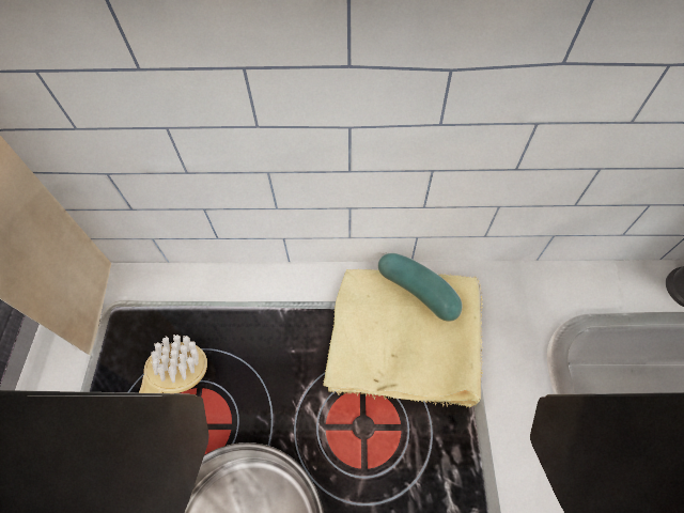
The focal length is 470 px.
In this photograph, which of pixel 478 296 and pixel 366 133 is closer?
pixel 366 133

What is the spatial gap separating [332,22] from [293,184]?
11.2 centimetres

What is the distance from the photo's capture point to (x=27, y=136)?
0.26 meters

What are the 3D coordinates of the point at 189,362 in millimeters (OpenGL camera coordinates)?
(-100, -70, -308)

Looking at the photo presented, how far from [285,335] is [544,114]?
0.22m

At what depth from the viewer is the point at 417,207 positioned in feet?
1.03

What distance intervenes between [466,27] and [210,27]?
0.11m

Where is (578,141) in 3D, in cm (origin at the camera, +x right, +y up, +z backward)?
(13.2, 6.4, -26.0)

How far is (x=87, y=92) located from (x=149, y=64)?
1.58 inches

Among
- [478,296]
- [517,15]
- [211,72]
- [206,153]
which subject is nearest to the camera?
[517,15]

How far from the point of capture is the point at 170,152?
269mm

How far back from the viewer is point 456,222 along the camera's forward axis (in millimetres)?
330

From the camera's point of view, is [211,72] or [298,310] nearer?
[211,72]

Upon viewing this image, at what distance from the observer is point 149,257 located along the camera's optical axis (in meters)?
0.37

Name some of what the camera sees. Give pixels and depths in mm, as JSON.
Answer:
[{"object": "yellow brush", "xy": [173, 377], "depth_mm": 305}, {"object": "yellow napkin", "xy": [375, 359], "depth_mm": 327}]

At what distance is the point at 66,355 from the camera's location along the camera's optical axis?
344 millimetres

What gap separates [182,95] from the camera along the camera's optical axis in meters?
0.23

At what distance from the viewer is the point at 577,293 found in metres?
0.36
